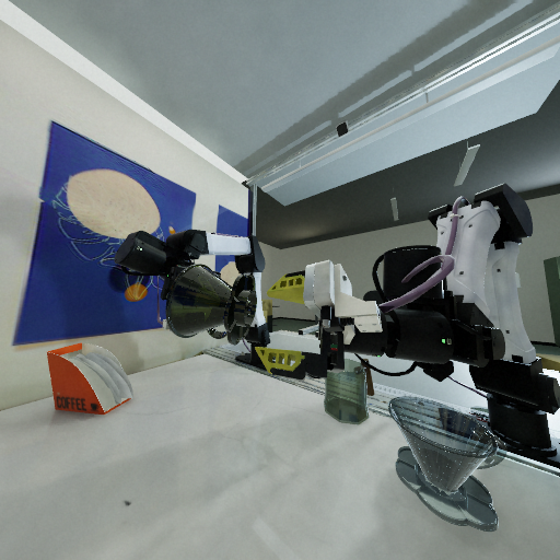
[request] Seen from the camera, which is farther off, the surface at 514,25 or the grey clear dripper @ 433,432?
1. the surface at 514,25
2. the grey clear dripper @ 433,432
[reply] 1
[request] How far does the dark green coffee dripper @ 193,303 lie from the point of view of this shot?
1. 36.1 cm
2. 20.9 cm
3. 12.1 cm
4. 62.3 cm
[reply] 2
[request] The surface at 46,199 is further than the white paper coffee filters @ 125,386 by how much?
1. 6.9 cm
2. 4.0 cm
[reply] 1
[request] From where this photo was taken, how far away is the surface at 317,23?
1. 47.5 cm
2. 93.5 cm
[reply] 1
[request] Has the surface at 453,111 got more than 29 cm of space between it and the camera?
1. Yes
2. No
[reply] 1
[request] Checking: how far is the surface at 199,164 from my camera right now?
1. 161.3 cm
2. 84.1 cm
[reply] 2
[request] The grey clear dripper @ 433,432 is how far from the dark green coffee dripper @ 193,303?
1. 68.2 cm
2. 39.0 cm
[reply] 2
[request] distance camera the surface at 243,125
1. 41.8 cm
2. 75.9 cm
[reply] 2
